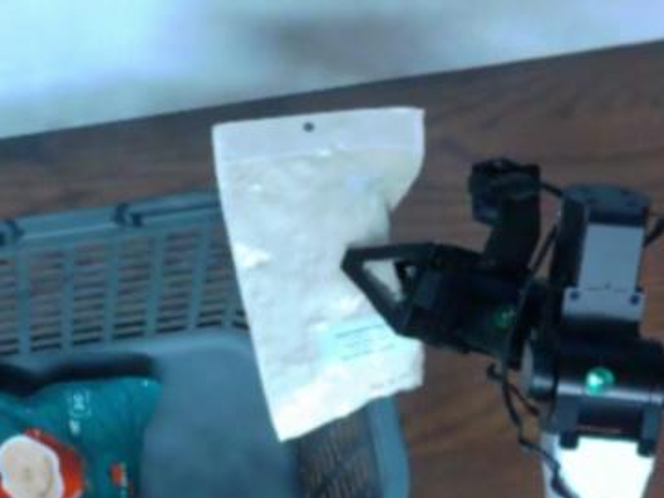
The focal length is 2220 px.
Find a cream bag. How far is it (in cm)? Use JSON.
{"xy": [345, 200], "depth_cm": 157.5}
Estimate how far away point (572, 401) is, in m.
1.366
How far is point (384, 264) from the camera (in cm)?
154.9
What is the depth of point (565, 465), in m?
1.368
